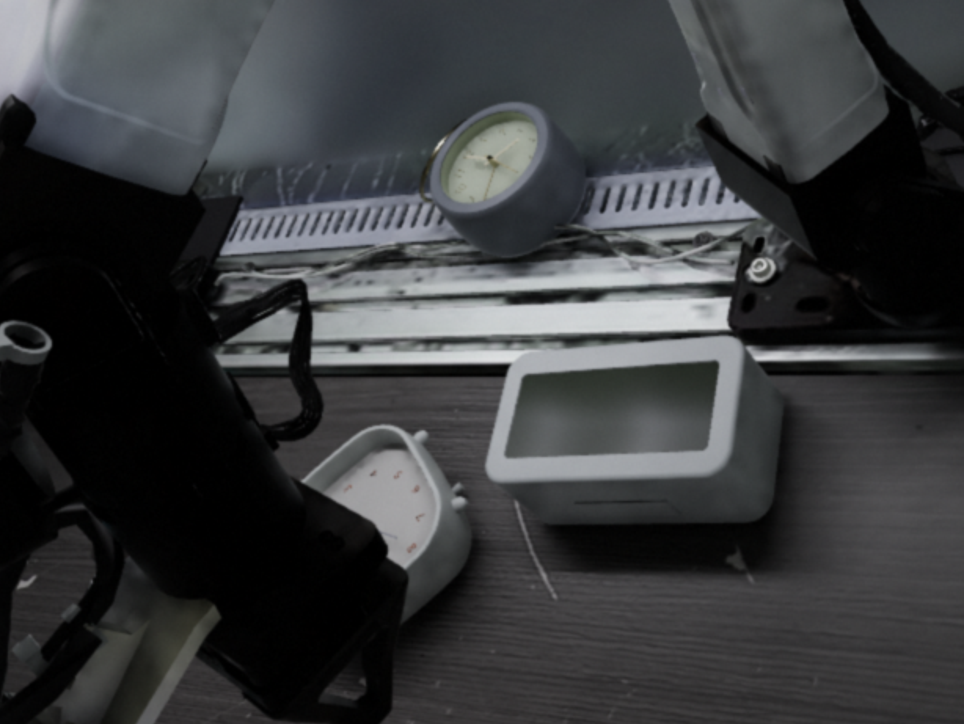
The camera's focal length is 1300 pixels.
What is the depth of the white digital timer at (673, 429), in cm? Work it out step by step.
Physical size: about 14.3 cm
Edges: (493, 432), (781, 428)
Apparent size = sqrt((781 - 493)^2 + (432 - 428)^2) = 288 px
Distance = focal length * physical size / apparent size = 1300 * 14.3 / 288 = 64.5 cm
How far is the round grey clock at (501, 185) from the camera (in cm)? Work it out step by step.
Physical size: about 8.6 cm
Edges: (458, 232), (557, 125)
Apparent size = sqrt((557 - 458)^2 + (232 - 125)^2) = 146 px
Distance = focal length * physical size / apparent size = 1300 * 8.6 / 146 = 76.6 cm
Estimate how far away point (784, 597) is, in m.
0.592
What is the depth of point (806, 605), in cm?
58.5
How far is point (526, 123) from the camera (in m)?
0.789
